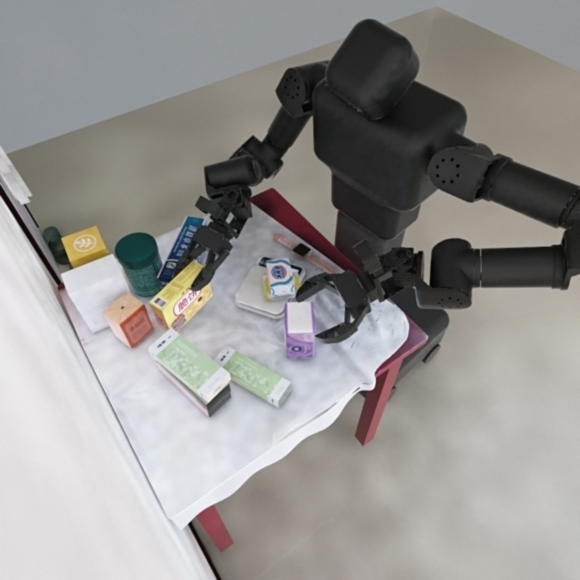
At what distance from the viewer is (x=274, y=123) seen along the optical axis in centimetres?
130.9

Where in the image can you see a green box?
(193,374)

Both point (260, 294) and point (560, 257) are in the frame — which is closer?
point (560, 257)

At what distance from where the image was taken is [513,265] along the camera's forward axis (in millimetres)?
829

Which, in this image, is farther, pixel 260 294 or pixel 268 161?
pixel 268 161

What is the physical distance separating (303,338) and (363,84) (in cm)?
54.7

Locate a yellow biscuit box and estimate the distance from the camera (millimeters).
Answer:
[168, 314], 1083 millimeters

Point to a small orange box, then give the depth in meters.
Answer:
(132,322), 1.118 meters

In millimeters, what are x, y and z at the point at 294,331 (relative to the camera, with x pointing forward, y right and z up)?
(1061, 10, -94)

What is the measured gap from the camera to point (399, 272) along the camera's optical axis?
0.910 metres

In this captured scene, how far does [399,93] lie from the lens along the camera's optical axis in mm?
939

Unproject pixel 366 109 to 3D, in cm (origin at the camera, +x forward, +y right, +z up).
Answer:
(93.1, 15.3, 35.9)

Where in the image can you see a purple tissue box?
(295,346)

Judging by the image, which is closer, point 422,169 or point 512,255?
point 512,255

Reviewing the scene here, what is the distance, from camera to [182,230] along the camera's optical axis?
130.9 centimetres

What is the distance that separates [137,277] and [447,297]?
76.2 cm

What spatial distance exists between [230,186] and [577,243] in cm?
74.1

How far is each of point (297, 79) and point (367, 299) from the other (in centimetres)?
58.7

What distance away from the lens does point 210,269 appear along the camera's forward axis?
1110mm

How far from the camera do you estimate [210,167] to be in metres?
1.168

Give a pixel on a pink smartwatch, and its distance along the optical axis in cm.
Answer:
(300, 251), 135.3 cm

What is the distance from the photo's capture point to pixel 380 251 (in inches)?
52.07
